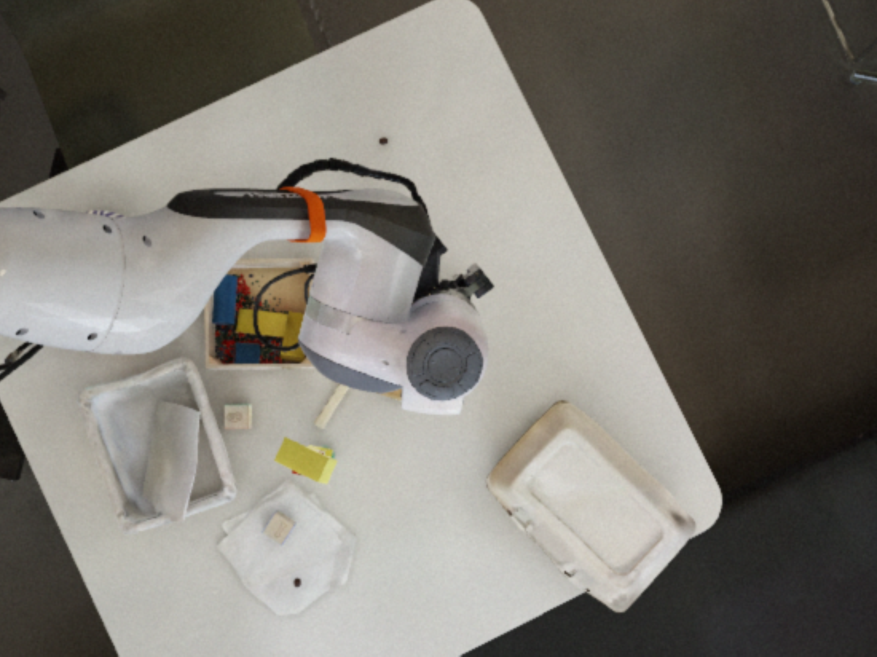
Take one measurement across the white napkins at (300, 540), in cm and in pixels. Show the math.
Real size ≈ 13.7 cm
Endpoints: (242, 583), (333, 517)
Apparent size = √((333 - 242)² + (583 - 517)²) = 112 px
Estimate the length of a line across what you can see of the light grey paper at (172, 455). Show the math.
Real size ≈ 13.1 cm
Endpoints: (164, 514), (180, 405)
Apparent size = √((180 - 164)² + (514 - 405)²) = 110 px
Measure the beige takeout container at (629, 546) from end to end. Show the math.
Real size ≈ 23.2 cm
Endpoints: (518, 439), (659, 573)
Apparent size = √((659 - 518)² + (573 - 439)²) = 195 px
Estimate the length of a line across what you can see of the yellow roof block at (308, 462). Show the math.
Real size ≈ 6.4 cm
Endpoints: (279, 449), (331, 473)
Apparent size = √((331 - 279)² + (473 - 449)²) = 57 px
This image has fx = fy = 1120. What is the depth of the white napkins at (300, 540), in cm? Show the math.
Distance from the camera = focal length × real size / apparent size = 1120 × 13.7 / 112 = 137.0 cm
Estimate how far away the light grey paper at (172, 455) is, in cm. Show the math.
Distance from the camera = focal length × real size / apparent size = 1120 × 13.1 / 110 = 133.4 cm
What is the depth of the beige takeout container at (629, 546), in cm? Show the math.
Distance from the camera = focal length × real size / apparent size = 1120 × 23.2 / 195 = 133.3 cm
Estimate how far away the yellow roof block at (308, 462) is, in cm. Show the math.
Distance from the camera = focal length × real size / apparent size = 1120 × 6.4 / 57 = 125.8 cm
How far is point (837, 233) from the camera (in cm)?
220.2
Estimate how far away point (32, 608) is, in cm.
207.1
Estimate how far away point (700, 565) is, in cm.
166.4
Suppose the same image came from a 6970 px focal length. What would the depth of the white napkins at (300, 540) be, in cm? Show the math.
Distance from the camera = focal length × real size / apparent size = 6970 × 13.7 / 112 = 852.6 cm
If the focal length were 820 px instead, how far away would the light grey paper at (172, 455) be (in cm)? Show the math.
Distance from the camera = focal length × real size / apparent size = 820 × 13.1 / 110 = 97.7 cm
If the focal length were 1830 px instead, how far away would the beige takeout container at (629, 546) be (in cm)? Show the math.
Distance from the camera = focal length × real size / apparent size = 1830 × 23.2 / 195 = 217.7 cm
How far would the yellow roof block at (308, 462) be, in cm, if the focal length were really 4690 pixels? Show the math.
Distance from the camera = focal length × real size / apparent size = 4690 × 6.4 / 57 = 526.6 cm
